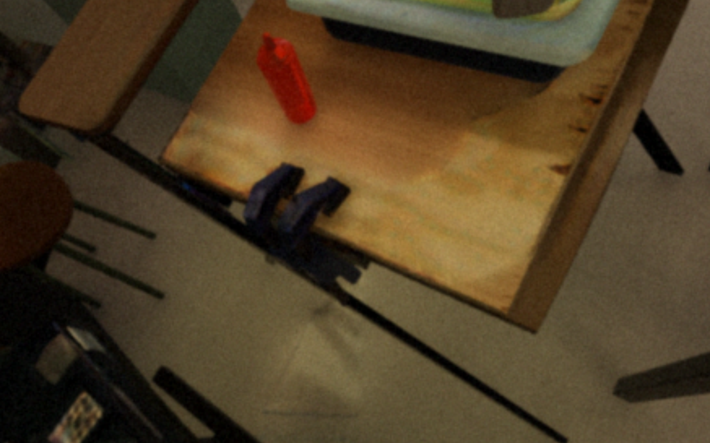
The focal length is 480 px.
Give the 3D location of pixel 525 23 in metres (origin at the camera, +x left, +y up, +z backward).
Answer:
(-0.111, 0.143, -0.386)

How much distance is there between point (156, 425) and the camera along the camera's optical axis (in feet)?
1.457

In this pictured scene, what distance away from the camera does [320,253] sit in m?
0.485

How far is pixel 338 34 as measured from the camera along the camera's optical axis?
0.498 metres

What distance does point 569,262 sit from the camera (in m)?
0.411

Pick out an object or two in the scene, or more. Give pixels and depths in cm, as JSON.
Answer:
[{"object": "stool", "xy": [15, 219], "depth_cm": 89.6}, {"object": "blue clamp", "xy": [320, 198], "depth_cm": 41.8}, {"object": "red squeeze bottle", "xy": [283, 72], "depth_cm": 41.5}]

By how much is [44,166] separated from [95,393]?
0.695m

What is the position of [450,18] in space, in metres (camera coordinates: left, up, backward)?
(-0.061, 0.157, -0.400)

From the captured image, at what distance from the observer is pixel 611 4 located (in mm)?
381

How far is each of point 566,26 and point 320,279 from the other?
11.99 inches

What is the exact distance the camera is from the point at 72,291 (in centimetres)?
117.1

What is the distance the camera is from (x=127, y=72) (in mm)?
432

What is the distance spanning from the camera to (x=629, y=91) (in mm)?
458
